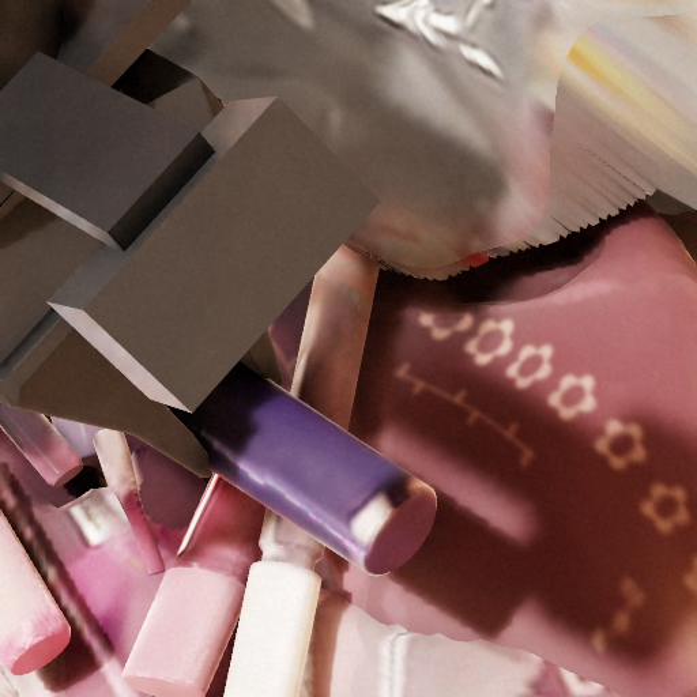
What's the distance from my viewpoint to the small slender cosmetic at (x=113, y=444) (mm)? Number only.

517

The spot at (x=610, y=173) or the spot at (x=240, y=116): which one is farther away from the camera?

spot at (x=610, y=173)

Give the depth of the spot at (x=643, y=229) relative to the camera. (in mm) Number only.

517

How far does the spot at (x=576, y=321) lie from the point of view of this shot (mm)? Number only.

512

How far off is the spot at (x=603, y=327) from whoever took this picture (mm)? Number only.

510

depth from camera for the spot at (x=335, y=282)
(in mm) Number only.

514

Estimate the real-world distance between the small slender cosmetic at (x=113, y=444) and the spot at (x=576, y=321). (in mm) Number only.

101

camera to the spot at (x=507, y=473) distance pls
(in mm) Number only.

500

